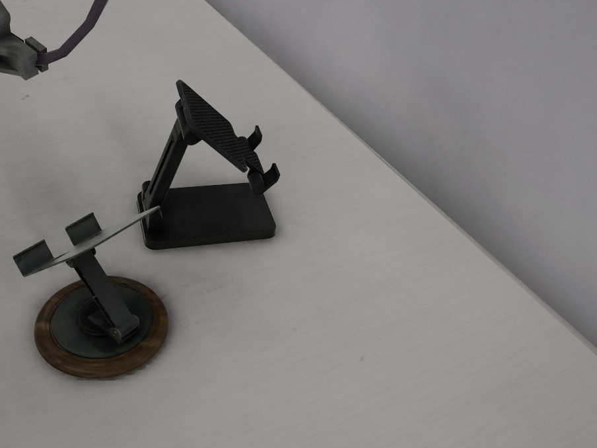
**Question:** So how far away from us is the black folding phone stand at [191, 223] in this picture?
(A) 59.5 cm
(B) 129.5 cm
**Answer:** A

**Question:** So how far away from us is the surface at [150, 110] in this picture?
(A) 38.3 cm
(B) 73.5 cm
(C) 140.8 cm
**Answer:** B

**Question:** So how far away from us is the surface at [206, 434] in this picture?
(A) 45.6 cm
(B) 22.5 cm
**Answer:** A

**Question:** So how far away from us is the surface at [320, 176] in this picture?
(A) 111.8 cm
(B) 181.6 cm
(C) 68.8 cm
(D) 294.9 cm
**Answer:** C

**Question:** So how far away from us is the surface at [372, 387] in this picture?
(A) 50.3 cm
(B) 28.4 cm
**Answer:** A

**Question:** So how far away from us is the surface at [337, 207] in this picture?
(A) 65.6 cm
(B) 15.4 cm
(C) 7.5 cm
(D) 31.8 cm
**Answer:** A

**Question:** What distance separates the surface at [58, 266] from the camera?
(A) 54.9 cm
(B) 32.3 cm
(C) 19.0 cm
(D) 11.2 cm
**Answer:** A

